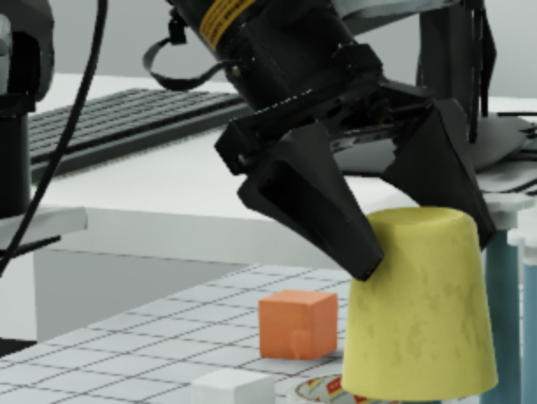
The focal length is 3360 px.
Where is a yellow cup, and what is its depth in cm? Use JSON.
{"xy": [446, 332], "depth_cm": 158.6}
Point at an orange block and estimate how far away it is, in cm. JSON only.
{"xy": [300, 320], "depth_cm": 192.0}
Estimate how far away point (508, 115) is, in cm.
263.8
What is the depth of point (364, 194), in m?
2.388
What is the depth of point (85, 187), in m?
2.431
